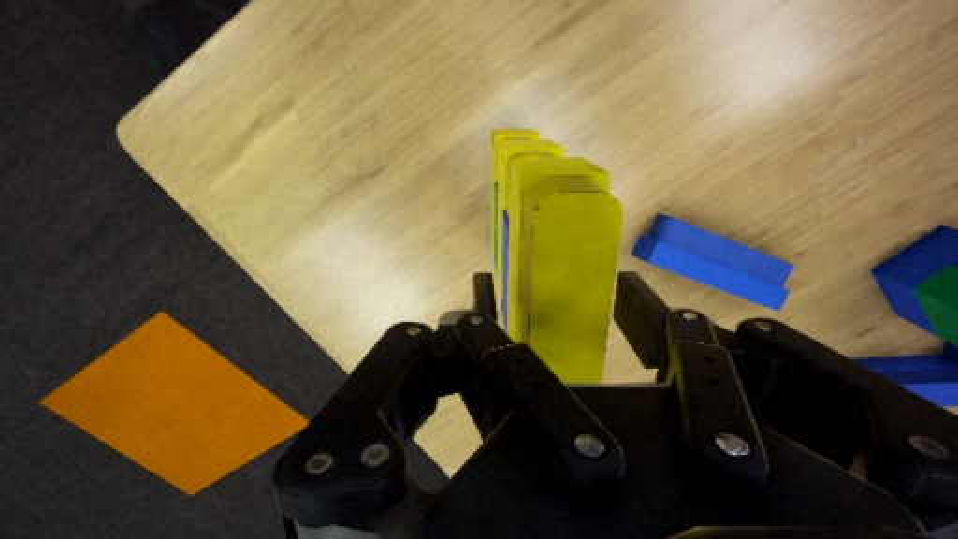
The estimate for the length of the long blue block at (685, 251) is 122 millimetres.
Straight-line distance, the yellow block at (571, 322) to the blue block at (887, 274): 388 millimetres.
A grasp on the long blue block at (685, 251) requires a jaw opening of about 39 millimetres.
